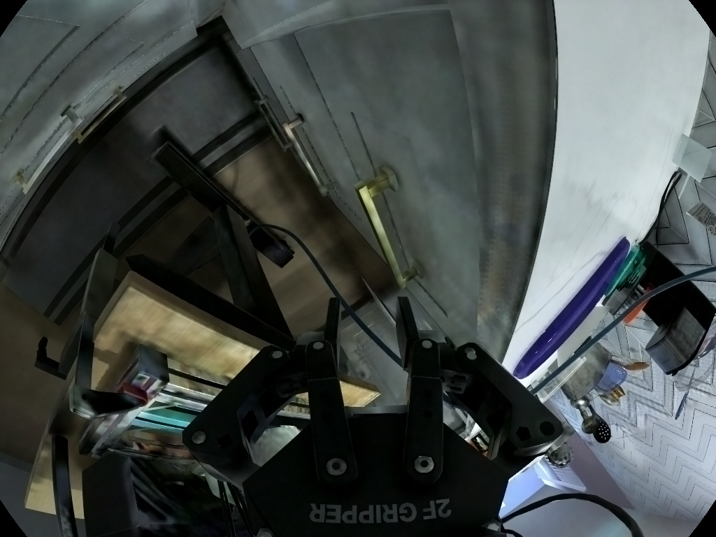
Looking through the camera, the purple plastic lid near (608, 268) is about 17 cm away.
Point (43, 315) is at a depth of 71 cm.
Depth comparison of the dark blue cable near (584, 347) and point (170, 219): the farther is point (170, 219).
